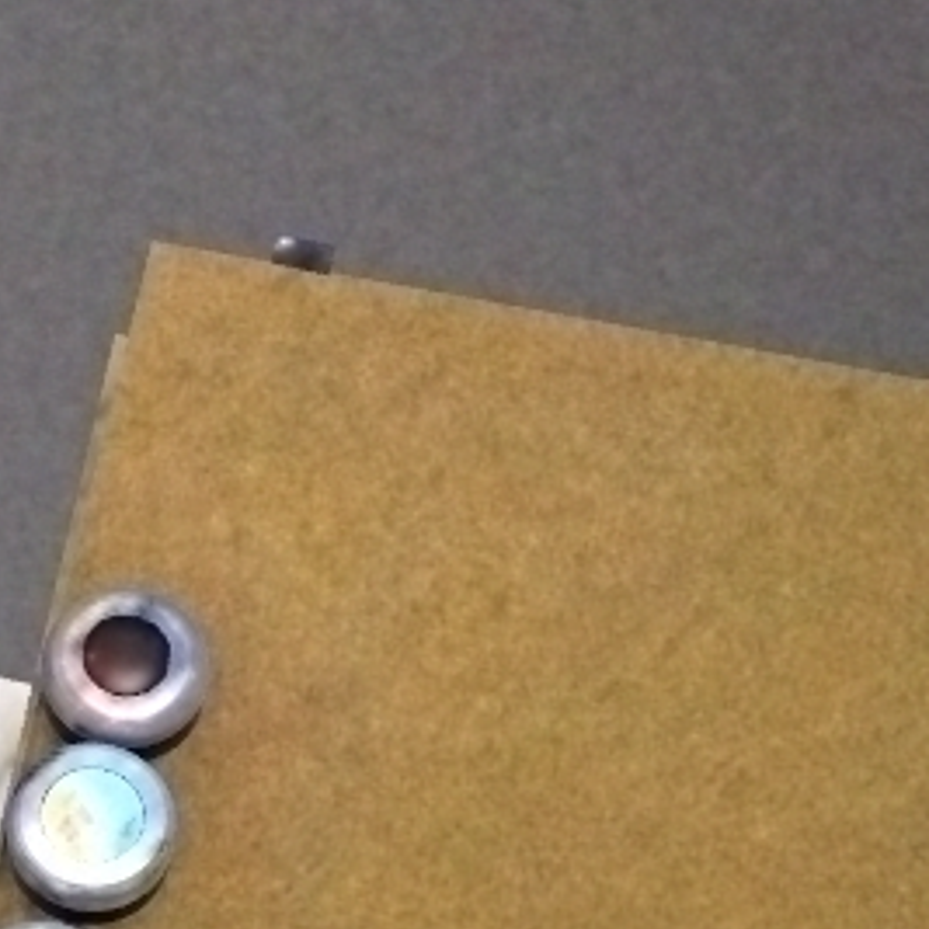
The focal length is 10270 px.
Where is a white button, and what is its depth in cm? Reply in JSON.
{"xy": [95, 902], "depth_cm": 439.8}
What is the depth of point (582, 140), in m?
5.959
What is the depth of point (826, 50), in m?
5.985
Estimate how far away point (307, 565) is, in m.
4.501
